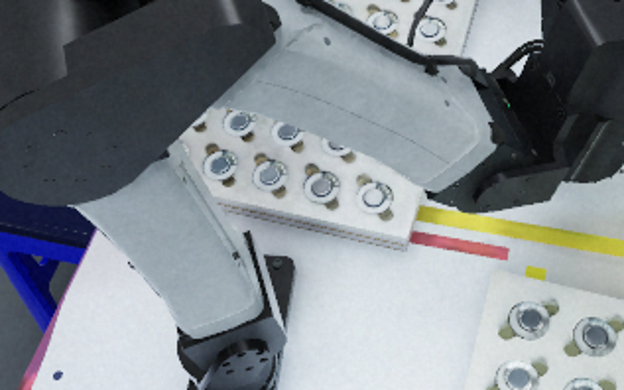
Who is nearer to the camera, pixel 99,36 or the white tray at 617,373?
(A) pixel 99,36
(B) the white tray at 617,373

A

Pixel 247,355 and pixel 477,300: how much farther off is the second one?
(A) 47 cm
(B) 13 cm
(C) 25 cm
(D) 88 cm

B

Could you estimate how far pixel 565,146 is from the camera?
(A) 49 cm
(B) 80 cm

A

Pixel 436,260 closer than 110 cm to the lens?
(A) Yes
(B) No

A

